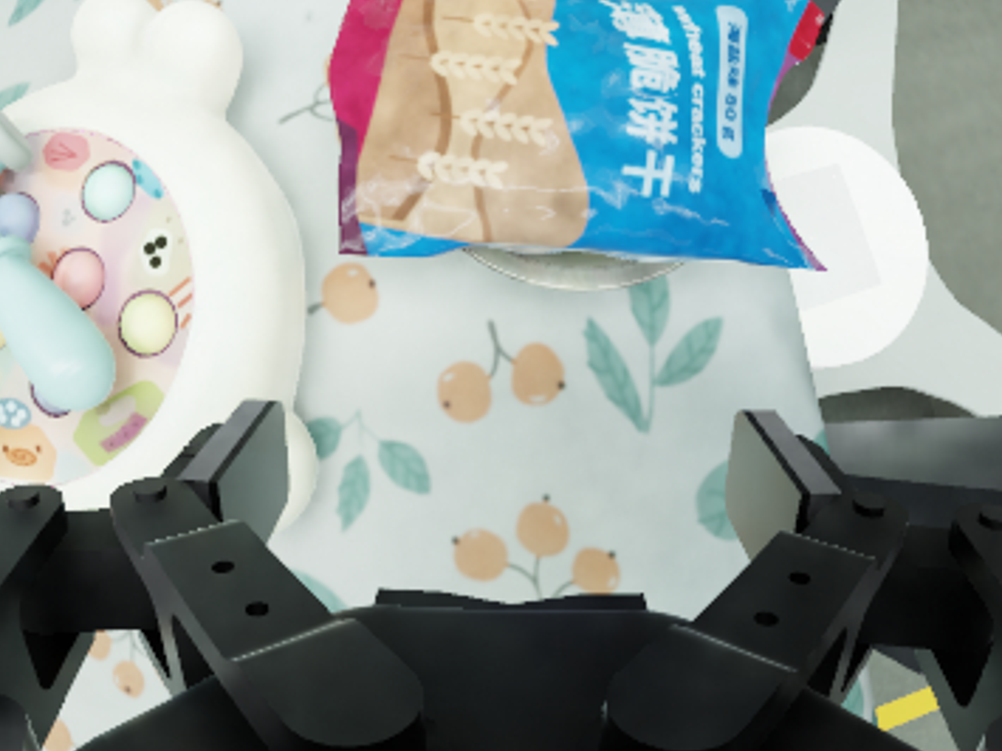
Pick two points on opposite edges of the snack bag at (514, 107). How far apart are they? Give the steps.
Physical size ≈ 15.1 cm
Endpoints: (330, 102), (767, 115)
Apparent size = √((767 - 330)² + (115 - 102)²) = 437 px
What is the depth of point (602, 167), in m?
0.244
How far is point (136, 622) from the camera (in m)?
0.099
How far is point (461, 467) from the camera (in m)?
0.308
